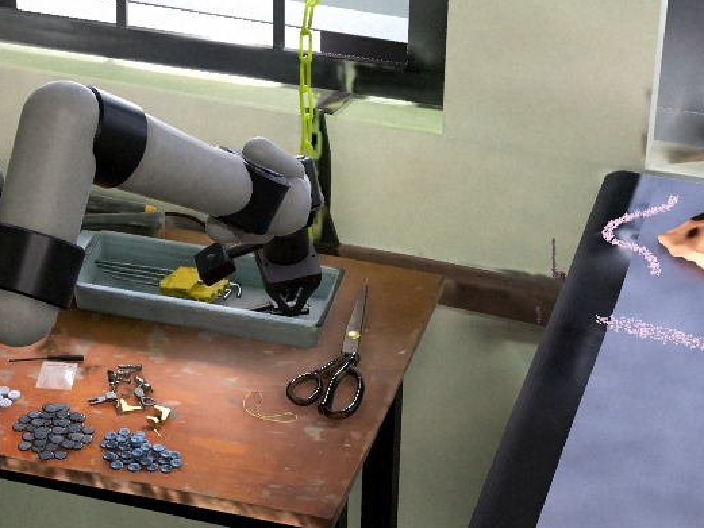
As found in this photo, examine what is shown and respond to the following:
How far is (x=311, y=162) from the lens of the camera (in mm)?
3093

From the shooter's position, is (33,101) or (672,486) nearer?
(33,101)

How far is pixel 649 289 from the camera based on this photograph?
3083 millimetres

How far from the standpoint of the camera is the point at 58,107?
259.0 cm

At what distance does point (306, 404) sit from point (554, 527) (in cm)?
51.9

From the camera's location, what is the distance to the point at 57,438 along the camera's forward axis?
10.276 ft

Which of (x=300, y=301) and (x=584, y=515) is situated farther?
(x=300, y=301)

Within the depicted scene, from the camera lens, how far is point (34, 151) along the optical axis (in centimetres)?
258.9

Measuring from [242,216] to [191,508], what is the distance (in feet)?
1.628

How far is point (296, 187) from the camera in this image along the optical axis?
2865mm

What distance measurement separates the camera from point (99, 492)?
125.15 inches

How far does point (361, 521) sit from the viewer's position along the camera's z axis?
141.18 inches

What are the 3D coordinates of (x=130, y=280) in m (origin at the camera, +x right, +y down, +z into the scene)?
(-0.273, 0.020, 3.362)

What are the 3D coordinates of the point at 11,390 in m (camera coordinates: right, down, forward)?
(-0.401, 0.149, 3.206)

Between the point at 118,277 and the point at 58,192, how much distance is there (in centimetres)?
78.3

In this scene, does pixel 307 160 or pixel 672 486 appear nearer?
pixel 672 486

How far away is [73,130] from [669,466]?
2.371 ft
